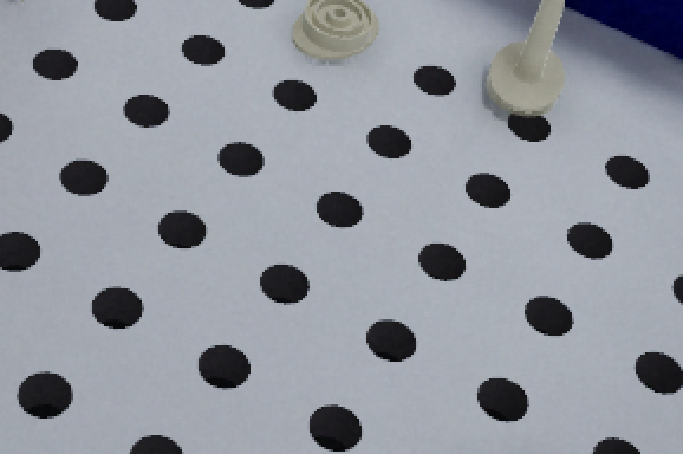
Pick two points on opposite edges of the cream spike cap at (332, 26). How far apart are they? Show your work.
Real size ≈ 1.8 cm
Edge pixels: (302, 11), (370, 45)
Apparent size = √((370 − 302)² + (45 − 11)²) = 76 px
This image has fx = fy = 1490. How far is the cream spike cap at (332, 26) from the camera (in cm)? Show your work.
Distance from the camera = focal length × real size / apparent size = 1490 × 1.8 / 76 = 35.3 cm
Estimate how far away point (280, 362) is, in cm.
29.0
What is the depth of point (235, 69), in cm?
34.4
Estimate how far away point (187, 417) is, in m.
0.278
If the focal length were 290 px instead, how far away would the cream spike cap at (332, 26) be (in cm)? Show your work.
Distance from the camera = focal length × real size / apparent size = 290 × 1.8 / 76 = 6.9 cm
